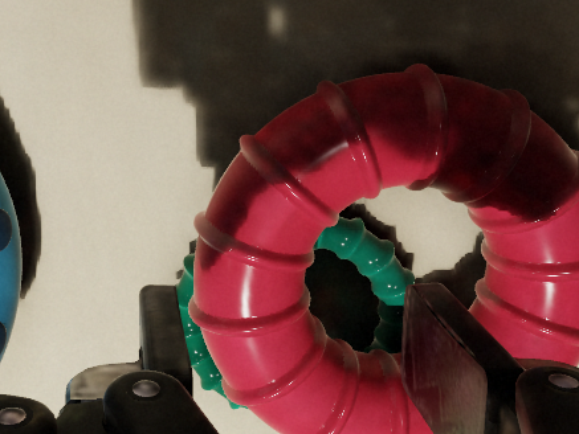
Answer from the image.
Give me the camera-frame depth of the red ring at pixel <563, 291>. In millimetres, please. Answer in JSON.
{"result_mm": 203}
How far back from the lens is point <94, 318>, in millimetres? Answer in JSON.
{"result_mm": 235}
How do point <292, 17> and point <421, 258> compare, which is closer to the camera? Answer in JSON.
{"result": "point <292, 17>"}
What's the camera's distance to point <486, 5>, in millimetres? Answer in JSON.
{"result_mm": 202}
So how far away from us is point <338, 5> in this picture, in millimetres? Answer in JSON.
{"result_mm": 200}
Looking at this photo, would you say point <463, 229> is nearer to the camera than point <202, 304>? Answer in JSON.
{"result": false}
